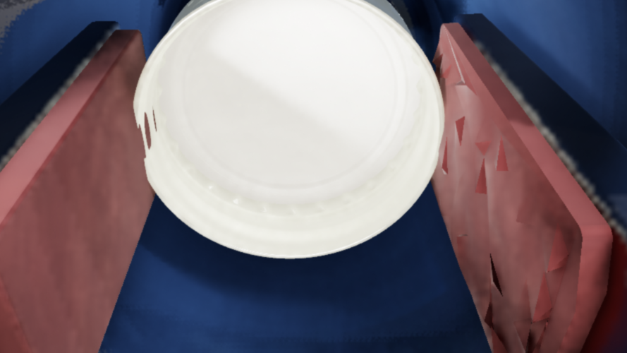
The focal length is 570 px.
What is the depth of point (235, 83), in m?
0.080
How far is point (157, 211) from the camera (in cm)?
10.6
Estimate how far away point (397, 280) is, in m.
0.101
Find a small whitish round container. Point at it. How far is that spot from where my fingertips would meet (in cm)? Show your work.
Where the fingertips would meet: pixel (289, 99), depth ≈ 7.8 cm
Small whitish round container: pixel (273, 159), depth ≈ 8.7 cm
Ahead = object depth - fingertip depth = 8.7 - 7.8 = 0.9 cm
Right of the fingertips ≈ -0.3 cm
Down from the fingertips ≈ 0.8 cm
Straight-line distance = √(ahead² + right² + down²) = √(0.9² + (-0.3)² + 0.8²) = 1.2 cm
